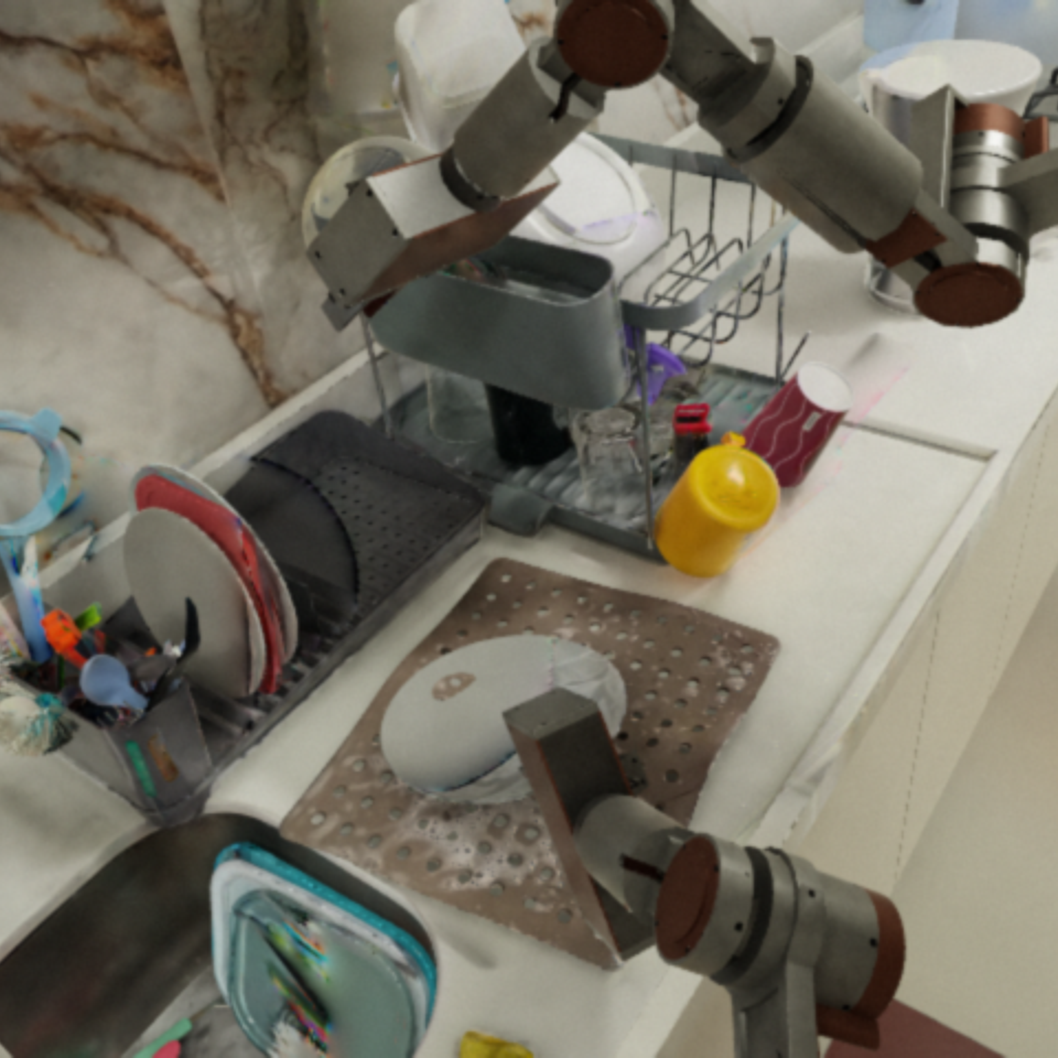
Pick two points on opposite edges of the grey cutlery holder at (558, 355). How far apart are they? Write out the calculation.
True size ~ 13.1 cm
Edge pixels: (489, 383), (529, 238)
Size in pixels = sqrt((529 - 489)**2 + (383 - 238)**2) = 150 px
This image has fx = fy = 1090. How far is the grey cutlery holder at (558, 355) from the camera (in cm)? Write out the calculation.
Distance = focal length * true size / size in pixels = 1090 * 13.1 / 150 = 95.2 cm
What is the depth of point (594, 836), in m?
0.603
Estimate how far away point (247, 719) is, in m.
0.926
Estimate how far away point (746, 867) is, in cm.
50.4
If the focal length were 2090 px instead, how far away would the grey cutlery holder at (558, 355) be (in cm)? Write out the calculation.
Distance = focal length * true size / size in pixels = 2090 * 13.1 / 150 = 182.5 cm
